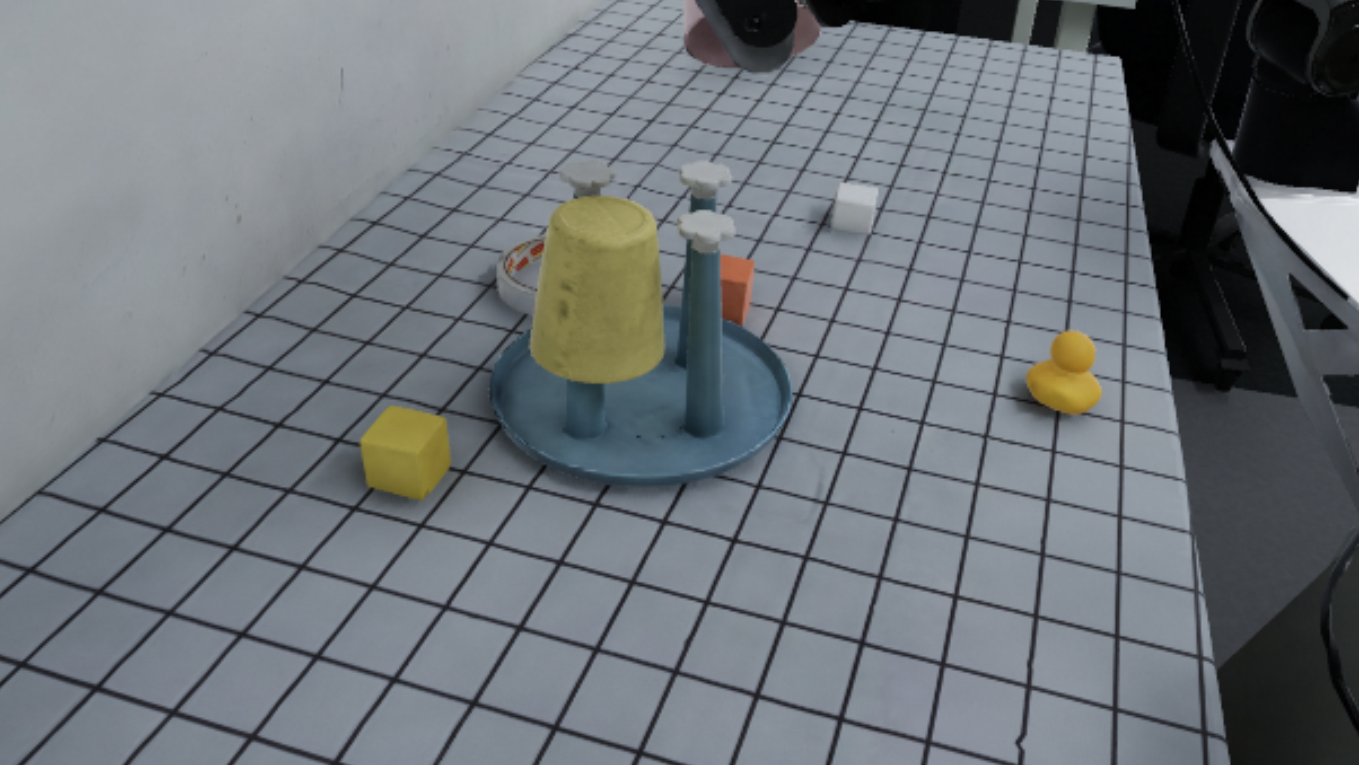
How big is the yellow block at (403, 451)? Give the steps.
Real size ≈ 5.2 cm
Edge pixels: (361, 441), (450, 463)
Size in pixels = sqrt((450 - 361)^2 + (463 - 441)^2) = 92 px
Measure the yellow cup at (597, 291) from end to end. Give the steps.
Real size ≈ 10.1 cm
Edge pixels: (597, 196), (597, 383)
Size in pixels = 383 - 196 = 187 px
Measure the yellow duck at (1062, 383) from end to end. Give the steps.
Real size ≈ 4.6 cm
Edge pixels: (1043, 403), (1094, 352)
Size in pixels = sqrt((1094 - 1043)^2 + (403 - 352)^2) = 72 px
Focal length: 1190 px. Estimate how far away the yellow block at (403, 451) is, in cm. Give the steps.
Distance from the camera = focal length * real size / size in pixels = 1190 * 5.2 / 92 = 67.3 cm
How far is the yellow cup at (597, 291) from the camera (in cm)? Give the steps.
Distance from the camera = focal length * real size / size in pixels = 1190 * 10.1 / 187 = 64.3 cm
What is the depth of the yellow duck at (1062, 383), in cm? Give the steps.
Distance from the camera = focal length * real size / size in pixels = 1190 * 4.6 / 72 = 76.0 cm
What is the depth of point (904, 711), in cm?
53.8
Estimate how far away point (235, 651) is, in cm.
54.2
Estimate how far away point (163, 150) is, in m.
0.681
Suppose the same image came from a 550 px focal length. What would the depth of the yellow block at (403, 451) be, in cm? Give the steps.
Distance from the camera = focal length * real size / size in pixels = 550 * 5.2 / 92 = 31.1 cm
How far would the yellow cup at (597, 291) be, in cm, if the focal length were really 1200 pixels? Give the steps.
Distance from the camera = focal length * real size / size in pixels = 1200 * 10.1 / 187 = 64.8 cm
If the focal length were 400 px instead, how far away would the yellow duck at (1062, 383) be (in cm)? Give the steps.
Distance from the camera = focal length * real size / size in pixels = 400 * 4.6 / 72 = 25.6 cm
